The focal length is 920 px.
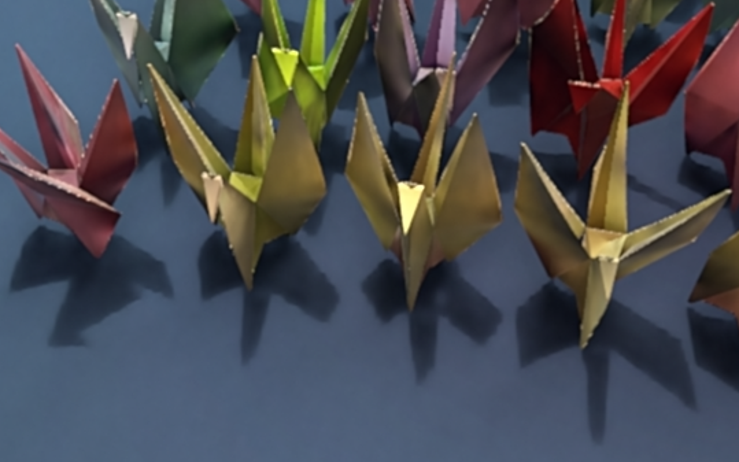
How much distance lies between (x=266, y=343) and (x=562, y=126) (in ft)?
0.362

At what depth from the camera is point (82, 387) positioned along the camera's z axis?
240mm

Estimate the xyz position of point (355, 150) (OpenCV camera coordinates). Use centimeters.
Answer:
(-0.3, -2.0, 22.5)

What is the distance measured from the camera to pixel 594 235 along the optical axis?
0.762ft

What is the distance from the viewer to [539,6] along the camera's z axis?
311 mm

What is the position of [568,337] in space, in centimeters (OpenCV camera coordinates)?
(5.3, 2.9, 24.9)

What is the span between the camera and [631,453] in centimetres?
22.8

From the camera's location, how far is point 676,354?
0.807ft

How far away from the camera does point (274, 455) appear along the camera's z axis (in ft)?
0.746

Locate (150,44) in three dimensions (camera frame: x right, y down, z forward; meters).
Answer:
(-0.061, -0.052, 0.257)

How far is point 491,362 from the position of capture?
0.244 m

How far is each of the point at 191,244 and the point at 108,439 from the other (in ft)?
0.210

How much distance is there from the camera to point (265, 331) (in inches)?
9.88

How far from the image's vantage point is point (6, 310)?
0.838ft
